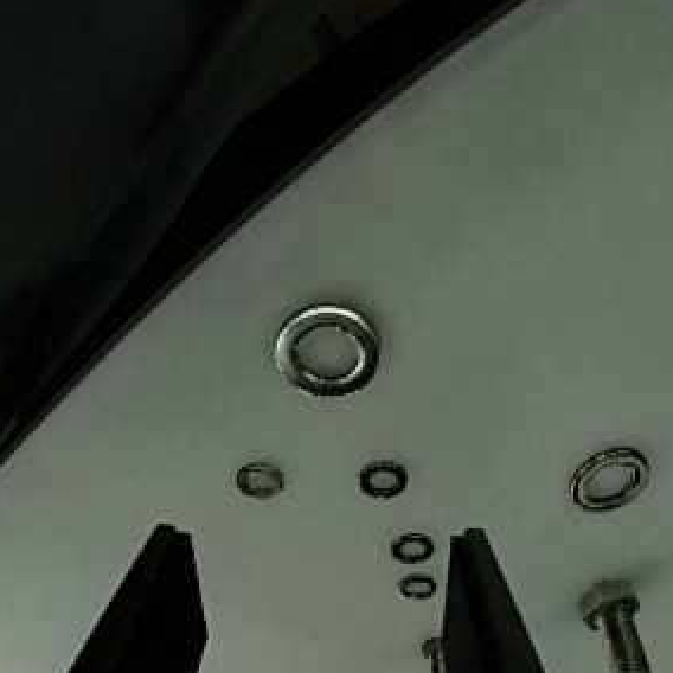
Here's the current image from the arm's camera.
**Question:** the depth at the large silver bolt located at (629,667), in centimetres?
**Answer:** Approximately 23.6 cm.

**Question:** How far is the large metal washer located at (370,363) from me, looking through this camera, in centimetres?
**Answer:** Looks like 20.5 cm.

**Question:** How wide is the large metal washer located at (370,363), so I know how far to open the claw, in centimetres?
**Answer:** About 3.6 cm, judging by the image.

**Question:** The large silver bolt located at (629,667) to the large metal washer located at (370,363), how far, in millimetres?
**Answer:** ~190 mm

